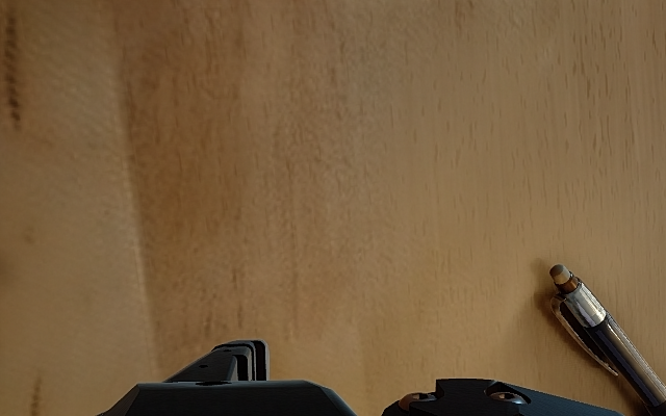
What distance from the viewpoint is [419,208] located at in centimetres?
24.4

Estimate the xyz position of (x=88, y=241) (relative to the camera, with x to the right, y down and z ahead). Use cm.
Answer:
(-6.0, 0.8, 19.3)

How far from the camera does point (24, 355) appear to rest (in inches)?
7.37

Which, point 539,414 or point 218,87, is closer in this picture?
point 539,414

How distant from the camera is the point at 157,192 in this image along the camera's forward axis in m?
0.200

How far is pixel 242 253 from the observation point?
0.703 ft

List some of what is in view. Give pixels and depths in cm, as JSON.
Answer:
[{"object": "dark blue pen", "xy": [598, 321], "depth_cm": 27.6}]

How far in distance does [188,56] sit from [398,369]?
11.5cm

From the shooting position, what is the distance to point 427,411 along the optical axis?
8.6cm

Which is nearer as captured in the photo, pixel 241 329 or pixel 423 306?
pixel 241 329

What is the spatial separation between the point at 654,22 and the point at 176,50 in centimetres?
18.6

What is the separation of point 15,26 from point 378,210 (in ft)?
0.365

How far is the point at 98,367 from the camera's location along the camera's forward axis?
0.197m

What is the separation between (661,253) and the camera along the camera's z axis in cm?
30.6

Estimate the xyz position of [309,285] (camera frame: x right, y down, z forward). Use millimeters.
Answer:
(-7, 22, 226)

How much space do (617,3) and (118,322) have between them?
20.4 centimetres

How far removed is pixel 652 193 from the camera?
0.300m

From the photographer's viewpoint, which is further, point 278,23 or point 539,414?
point 278,23
